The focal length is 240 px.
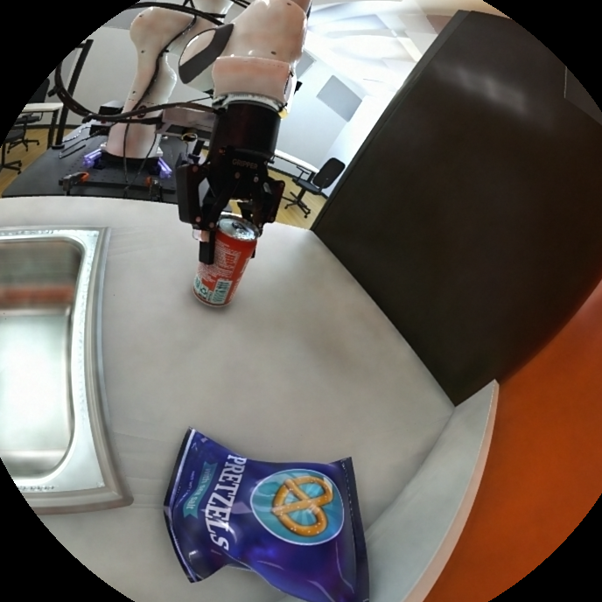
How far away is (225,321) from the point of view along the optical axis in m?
0.283

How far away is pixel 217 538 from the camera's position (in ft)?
0.264

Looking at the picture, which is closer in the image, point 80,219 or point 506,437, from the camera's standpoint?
point 506,437

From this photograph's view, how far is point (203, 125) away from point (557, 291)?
1.967 ft

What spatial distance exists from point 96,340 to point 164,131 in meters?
0.247

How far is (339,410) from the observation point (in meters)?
0.265

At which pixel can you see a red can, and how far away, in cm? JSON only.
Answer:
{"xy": [228, 254], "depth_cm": 23.9}

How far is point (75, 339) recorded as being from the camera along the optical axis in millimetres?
157

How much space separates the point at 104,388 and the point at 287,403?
0.184 m

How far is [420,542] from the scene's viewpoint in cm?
9.2

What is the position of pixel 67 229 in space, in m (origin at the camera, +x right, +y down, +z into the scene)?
(-0.348, -0.106, 0.224)

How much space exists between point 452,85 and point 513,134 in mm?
205

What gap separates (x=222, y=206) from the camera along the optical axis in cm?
21.8

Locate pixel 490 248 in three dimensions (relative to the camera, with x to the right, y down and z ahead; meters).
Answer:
(0.351, -0.100, 0.340)

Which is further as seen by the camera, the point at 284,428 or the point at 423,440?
the point at 423,440

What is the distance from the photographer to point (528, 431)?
13.4cm

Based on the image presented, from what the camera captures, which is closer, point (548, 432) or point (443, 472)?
point (548, 432)

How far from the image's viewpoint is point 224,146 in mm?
194

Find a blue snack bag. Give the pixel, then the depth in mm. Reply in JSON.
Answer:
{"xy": [235, 493], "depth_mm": 114}
